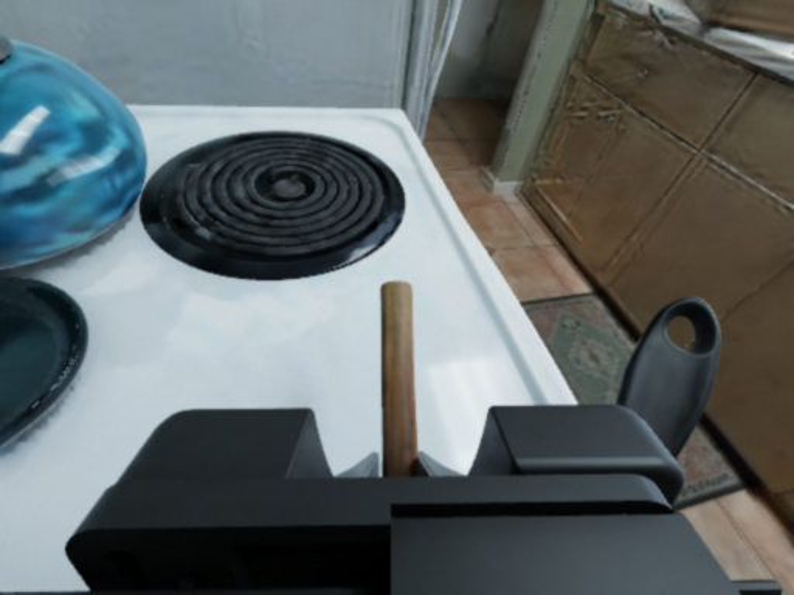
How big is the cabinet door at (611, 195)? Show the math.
Real span ≈ 51.9 cm
Opposite edges: (578, 238), (663, 129)
Span in the image = √((663 - 578)² + (238 - 129)²) = 138 px
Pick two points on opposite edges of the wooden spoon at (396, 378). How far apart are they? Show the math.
Real span ≈ 1.3 cm
Opposite edges: (381, 379), (413, 378)
Span in the image = √((413 - 381)² + (379 - 378)²) = 32 px
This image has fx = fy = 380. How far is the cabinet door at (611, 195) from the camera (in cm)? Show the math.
Depth = focal length · real span / span in the image = 380 · 51.9 / 138 = 142.9 cm
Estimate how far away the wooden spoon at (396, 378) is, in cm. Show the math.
Depth = focal length · real span / span in the image = 380 · 1.3 / 32 = 15.4 cm
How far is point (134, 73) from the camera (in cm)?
60.1
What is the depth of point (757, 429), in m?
1.098
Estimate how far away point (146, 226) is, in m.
0.318
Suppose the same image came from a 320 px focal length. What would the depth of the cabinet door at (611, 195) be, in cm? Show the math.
Depth = focal length · real span / span in the image = 320 · 51.9 / 138 = 120.3 cm
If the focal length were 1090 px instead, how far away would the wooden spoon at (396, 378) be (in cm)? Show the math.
Depth = focal length · real span / span in the image = 1090 · 1.3 / 32 = 44.3 cm
